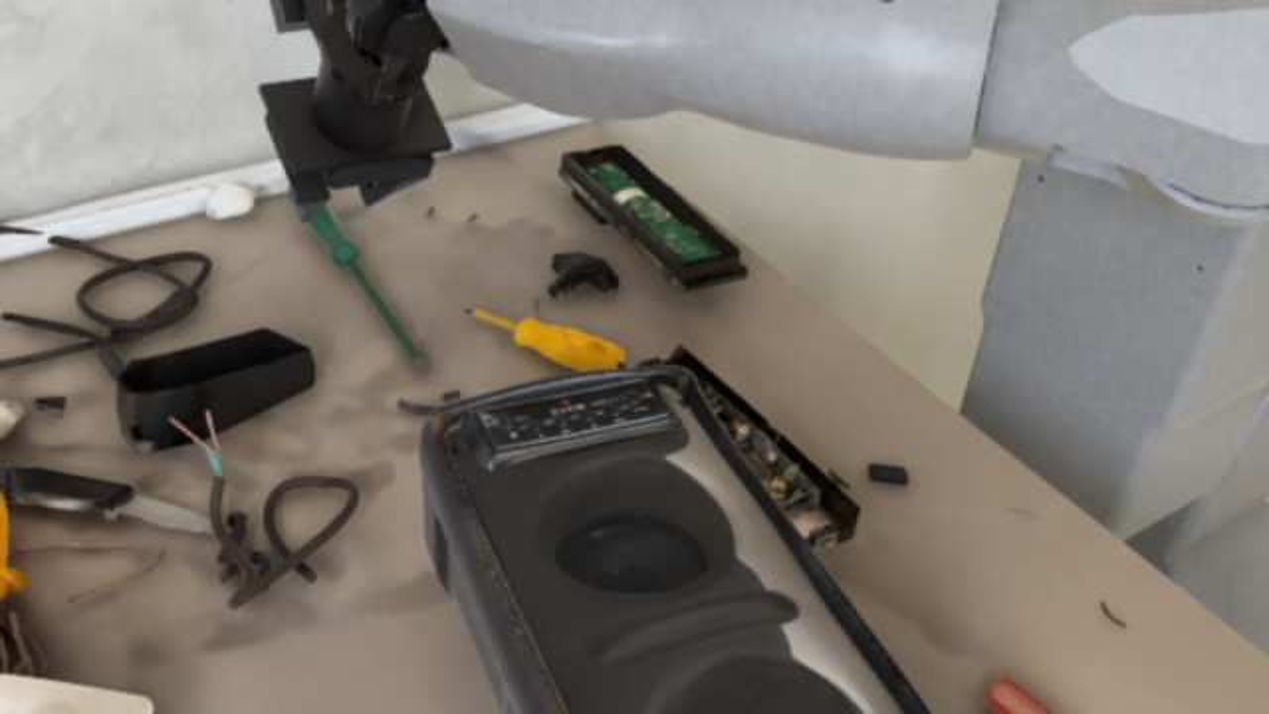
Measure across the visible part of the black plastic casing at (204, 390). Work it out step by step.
True size ≈ 11.9 cm
Endpoints: (117, 412), (315, 364)
Size in pixels = sqrt((315 - 117)^2 + (412 - 364)^2) = 204 px
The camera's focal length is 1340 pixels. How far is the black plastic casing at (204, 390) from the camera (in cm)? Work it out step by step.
Distance from the camera = focal length * true size / size in pixels = 1340 * 11.9 / 204 = 78.2 cm
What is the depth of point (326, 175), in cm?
81.9
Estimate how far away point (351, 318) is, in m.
0.895
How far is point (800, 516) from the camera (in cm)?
73.9
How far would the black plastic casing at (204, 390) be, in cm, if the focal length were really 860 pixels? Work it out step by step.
Distance from the camera = focal length * true size / size in pixels = 860 * 11.9 / 204 = 50.2 cm
